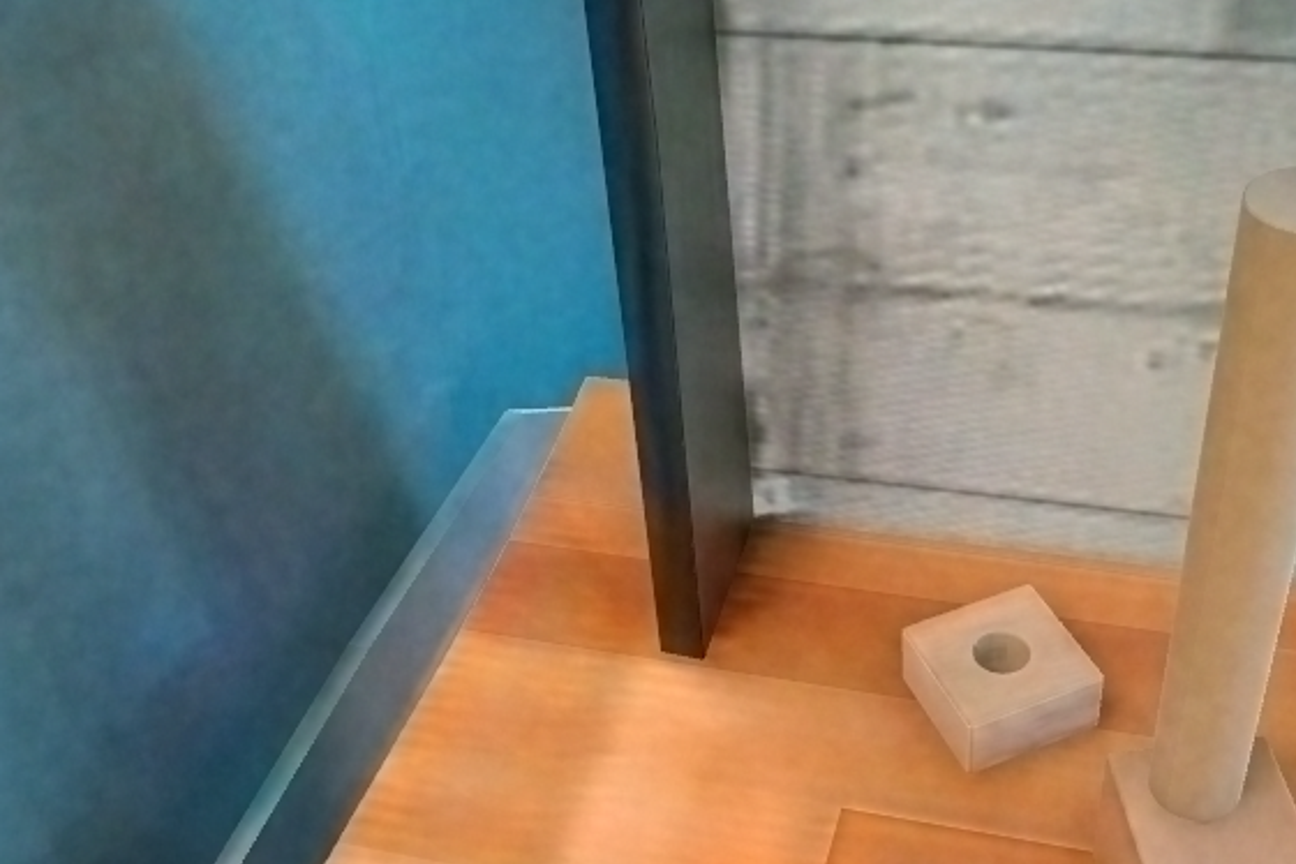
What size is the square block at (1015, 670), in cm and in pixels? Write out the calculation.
Real size ≈ 3.4 cm
Opposite edges: (922, 706), (1079, 646)
Size in pixels = √((1079 − 922)² + (706 − 646)²) = 168 px
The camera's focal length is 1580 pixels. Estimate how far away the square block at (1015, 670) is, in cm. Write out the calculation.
Distance from the camera = focal length × real size ÷ size in pixels = 1580 × 3.4 ÷ 168 = 32.0 cm
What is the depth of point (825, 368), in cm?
33.6
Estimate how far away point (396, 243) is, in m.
0.444
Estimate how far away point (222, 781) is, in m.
0.383
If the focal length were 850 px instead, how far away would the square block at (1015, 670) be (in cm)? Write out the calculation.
Distance from the camera = focal length × real size ÷ size in pixels = 850 × 3.4 ÷ 168 = 17.2 cm
